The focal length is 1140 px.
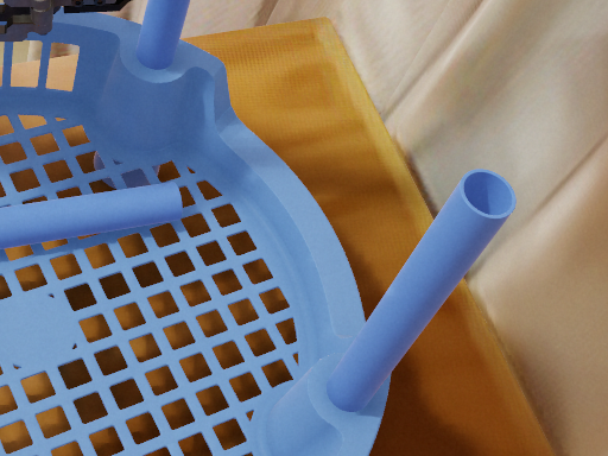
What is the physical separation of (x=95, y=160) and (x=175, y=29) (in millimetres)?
132

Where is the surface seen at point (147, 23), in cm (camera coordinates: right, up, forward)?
(-8.1, 10.6, 58.2)

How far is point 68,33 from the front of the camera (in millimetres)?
612

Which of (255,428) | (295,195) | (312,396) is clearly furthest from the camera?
(295,195)

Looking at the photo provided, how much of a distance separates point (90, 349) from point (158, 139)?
0.132 meters

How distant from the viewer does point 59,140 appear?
2.081 ft

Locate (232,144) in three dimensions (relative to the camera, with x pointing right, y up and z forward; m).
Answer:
(-0.041, 0.047, 0.640)

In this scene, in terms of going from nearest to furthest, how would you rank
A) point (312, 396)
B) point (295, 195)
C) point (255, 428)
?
point (312, 396) < point (255, 428) < point (295, 195)

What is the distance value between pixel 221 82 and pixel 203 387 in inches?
6.62

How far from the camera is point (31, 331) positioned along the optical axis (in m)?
0.568

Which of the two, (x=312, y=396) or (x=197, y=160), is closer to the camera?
(x=312, y=396)

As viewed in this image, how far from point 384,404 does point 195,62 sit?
8.41 inches

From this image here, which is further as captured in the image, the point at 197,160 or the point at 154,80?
the point at 197,160

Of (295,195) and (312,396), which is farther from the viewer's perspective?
(295,195)

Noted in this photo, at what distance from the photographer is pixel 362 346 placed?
488 mm

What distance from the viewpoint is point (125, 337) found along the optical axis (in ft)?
1.903

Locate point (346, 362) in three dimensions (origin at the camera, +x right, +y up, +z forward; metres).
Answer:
(0.018, -0.059, 0.506)

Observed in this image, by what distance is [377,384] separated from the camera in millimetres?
505

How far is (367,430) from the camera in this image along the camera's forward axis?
526 millimetres

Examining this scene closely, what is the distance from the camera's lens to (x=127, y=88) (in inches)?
23.98

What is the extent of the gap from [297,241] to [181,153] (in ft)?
0.290

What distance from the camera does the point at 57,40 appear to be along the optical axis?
2.017ft

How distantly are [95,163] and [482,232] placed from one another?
13.36 inches
